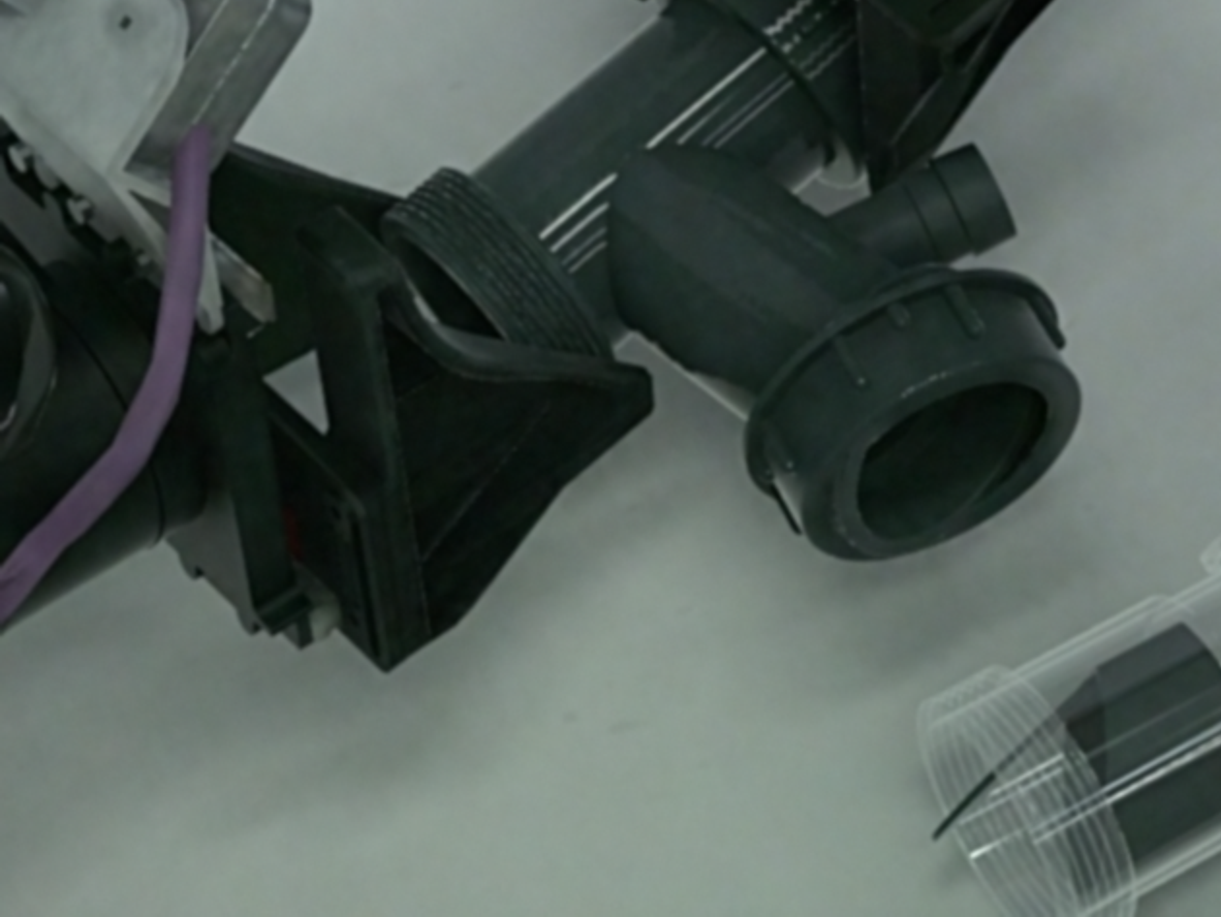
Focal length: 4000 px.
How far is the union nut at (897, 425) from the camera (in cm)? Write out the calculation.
Real size: about 6.8 cm
Endpoints: (763, 493), (1065, 342)
Size in the image = sqrt((1065 - 763)^2 + (493 - 342)^2) = 338 px
Depth = focal length * real size / size in the image = 4000 * 6.8 / 338 = 80.5 cm
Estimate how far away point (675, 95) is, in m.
0.822
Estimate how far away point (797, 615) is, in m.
0.867
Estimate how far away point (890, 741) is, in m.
0.849
